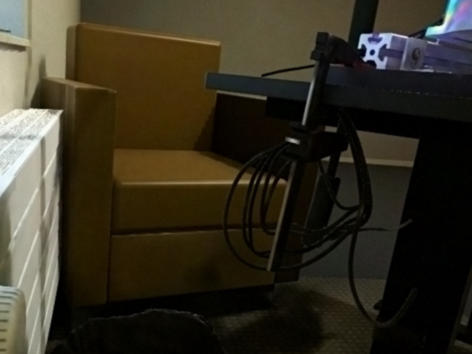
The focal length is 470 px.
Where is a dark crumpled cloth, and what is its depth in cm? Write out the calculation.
Pixel: (198, 339)
Edge pixels: (68, 334), (228, 353)
Apparent size = √((228 - 68)² + (353 - 334)²) = 161 px
Actual size ≈ 42.0 cm
Distance from the camera = focal length · actual size / apparent size = 470 · 42.0 / 161 = 122.6 cm
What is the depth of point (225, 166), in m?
1.569
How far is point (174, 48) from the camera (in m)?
1.709
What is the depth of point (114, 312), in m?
1.384
